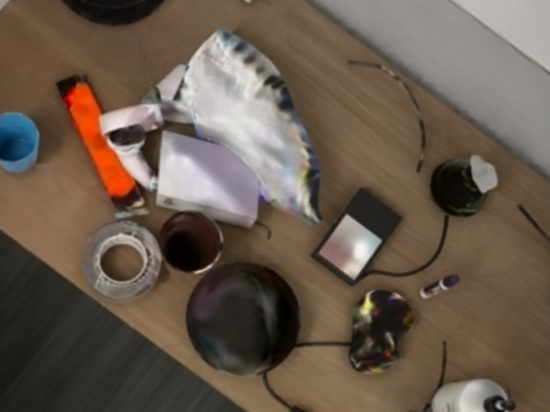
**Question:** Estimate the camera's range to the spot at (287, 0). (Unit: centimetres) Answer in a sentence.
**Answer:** From the lens, the spot at (287, 0) is about 143 cm away.

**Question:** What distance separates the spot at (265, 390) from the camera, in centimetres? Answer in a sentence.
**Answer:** Measured from the camera, the spot at (265, 390) is 125 cm away.

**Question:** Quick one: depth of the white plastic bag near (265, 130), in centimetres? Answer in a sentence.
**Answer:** The white plastic bag near (265, 130) has a depth from the camera of 126 cm.

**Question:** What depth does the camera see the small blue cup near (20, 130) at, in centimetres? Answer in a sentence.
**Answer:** The estimated depth of the small blue cup near (20, 130) from the camera is 125 cm.

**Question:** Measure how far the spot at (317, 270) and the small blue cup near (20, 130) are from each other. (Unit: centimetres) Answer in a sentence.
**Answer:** Measured point to point, the spot at (317, 270) and the small blue cup near (20, 130) are 51 cm apart.

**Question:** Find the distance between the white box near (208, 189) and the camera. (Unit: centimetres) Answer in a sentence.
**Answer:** The camera sees the white box near (208, 189) at a depth of 125 cm.

